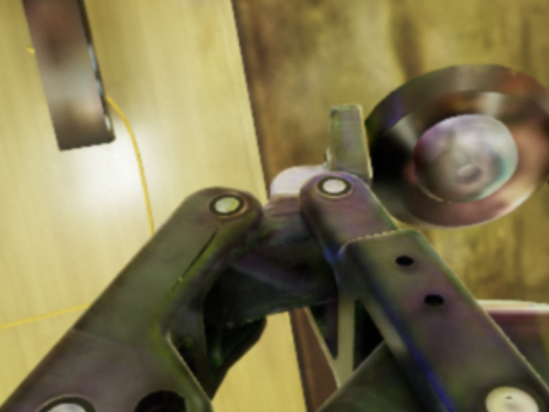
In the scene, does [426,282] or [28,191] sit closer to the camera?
[426,282]

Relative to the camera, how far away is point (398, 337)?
0.280 ft

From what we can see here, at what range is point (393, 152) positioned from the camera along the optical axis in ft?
0.494

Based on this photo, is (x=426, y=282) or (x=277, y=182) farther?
(x=277, y=182)

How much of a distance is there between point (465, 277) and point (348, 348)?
0.140 meters

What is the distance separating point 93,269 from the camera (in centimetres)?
107.0

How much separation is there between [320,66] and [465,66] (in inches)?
3.24

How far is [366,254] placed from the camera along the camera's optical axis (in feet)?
0.320

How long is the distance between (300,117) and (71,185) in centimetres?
86.4

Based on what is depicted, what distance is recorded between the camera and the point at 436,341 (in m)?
0.082

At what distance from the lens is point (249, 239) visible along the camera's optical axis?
114 millimetres

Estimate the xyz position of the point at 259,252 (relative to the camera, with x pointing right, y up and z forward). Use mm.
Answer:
(-2, -8, 119)

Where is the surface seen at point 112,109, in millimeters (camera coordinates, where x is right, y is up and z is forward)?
(-226, 136, 1001)

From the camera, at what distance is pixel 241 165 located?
1.009 metres

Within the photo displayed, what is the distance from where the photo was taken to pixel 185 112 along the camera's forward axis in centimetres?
99.5

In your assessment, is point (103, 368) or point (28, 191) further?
point (28, 191)

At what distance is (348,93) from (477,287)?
0.261 ft
